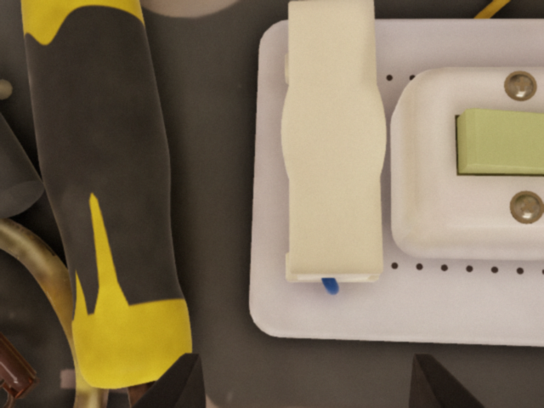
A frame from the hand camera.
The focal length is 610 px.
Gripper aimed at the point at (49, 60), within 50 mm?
no

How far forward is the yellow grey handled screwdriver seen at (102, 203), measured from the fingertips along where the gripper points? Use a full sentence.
For the fingertips to be even with the yellow grey handled screwdriver seen at (102, 203), the arm must advance 5.8 cm.

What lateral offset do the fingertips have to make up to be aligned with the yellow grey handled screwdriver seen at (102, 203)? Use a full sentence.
Compared with the fingertips, the yellow grey handled screwdriver seen at (102, 203) sits off to the side by 5.3 cm to the left.

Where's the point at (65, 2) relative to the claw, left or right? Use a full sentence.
Measured against the claw, the point at (65, 2) lies left.

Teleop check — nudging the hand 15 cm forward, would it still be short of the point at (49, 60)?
no

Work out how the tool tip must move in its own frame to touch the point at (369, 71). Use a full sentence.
The fingertips will meet the point at (369, 71) after a gripper-frame move of 1.4 cm to the right, 4.0 cm up and 5.8 cm forward.

